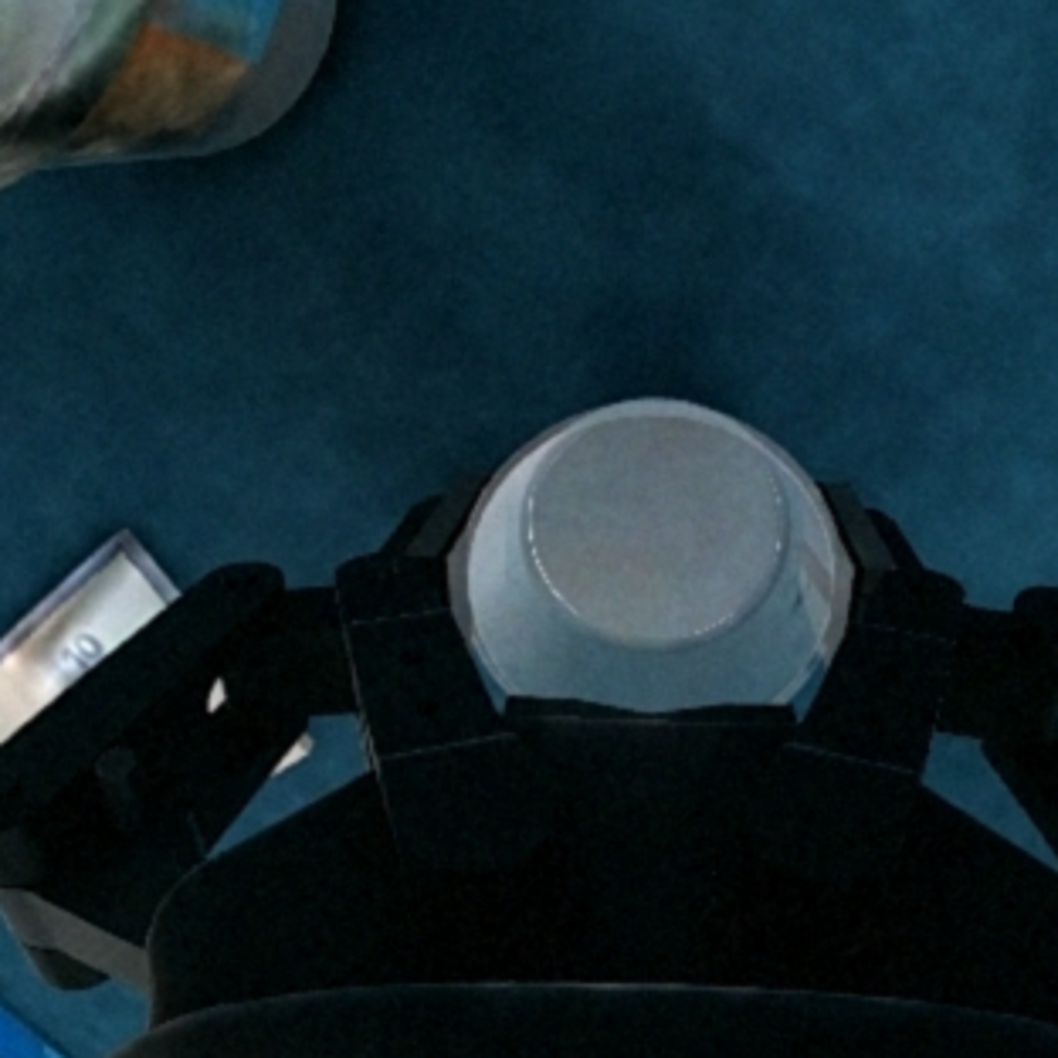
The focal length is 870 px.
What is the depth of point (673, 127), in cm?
17.0
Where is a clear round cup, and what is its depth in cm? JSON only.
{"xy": [608, 554], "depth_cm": 17.5}
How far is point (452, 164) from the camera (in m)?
0.17
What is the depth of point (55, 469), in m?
0.19
